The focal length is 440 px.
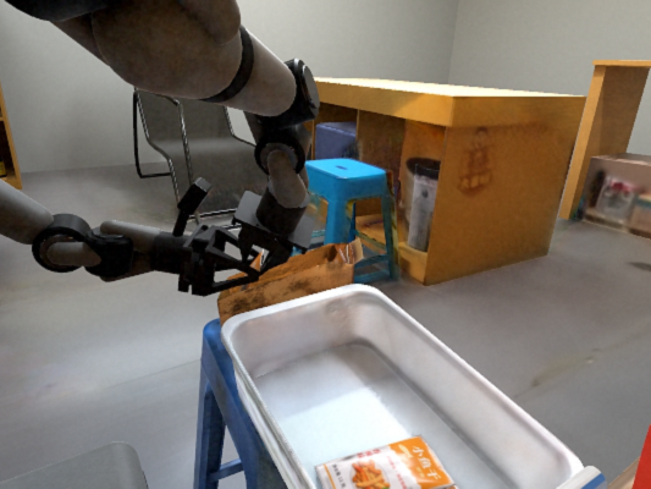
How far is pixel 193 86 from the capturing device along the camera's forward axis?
27.4cm

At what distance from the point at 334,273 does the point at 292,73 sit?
0.872 feet

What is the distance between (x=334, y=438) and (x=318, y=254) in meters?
0.28

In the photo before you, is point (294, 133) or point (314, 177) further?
point (314, 177)

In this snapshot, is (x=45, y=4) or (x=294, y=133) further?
(x=294, y=133)

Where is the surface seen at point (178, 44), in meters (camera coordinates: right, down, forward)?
(-0.080, -0.109, 0.242)

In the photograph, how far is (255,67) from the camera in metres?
0.33

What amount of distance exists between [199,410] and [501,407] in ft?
1.55

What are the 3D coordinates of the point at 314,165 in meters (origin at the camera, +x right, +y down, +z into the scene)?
(-0.043, -0.310, 1.744)

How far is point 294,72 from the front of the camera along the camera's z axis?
0.44 m

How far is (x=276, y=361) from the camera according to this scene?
547 mm

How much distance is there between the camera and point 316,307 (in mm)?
552

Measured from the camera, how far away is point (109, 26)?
0.23 meters

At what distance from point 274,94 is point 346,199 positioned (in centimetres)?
122.7

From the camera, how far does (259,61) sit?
0.34 m

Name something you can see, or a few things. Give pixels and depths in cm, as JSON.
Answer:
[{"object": "bright blue stool", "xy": [330, 176], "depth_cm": 161.1}, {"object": "white plastic tray", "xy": [358, 378], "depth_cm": 54.1}]

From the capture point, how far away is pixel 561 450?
38.0 cm

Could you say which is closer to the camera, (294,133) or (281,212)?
(294,133)
